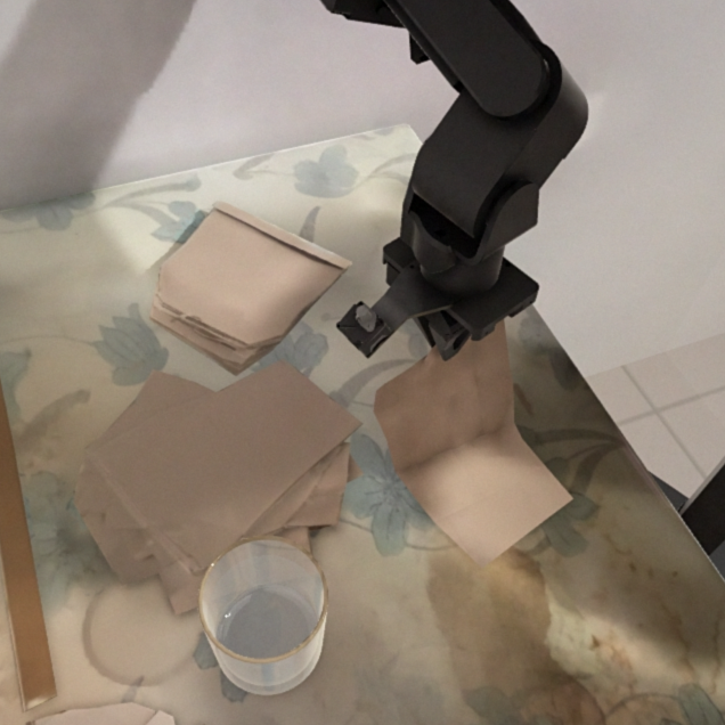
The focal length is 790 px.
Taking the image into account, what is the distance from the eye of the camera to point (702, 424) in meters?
1.715

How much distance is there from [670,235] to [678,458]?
49.1cm

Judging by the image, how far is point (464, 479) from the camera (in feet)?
2.257

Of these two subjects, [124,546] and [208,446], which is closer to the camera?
[124,546]

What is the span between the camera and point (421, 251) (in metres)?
0.532

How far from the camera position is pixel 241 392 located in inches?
28.51

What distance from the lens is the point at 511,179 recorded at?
476mm

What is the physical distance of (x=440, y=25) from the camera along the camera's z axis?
18.96 inches

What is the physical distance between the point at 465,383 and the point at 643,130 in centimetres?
70.0

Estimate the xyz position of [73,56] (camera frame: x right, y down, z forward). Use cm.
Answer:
(-28.5, -30.2, 76.5)

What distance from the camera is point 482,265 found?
53.0cm

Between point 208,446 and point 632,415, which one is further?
point 632,415

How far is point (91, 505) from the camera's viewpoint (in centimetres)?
65.7

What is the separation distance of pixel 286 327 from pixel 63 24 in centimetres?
35.8

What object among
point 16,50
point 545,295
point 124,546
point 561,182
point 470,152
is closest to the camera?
point 470,152

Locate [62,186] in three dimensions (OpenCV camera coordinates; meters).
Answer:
(-0.338, -0.198, 0.873)

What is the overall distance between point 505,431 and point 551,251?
0.695 m

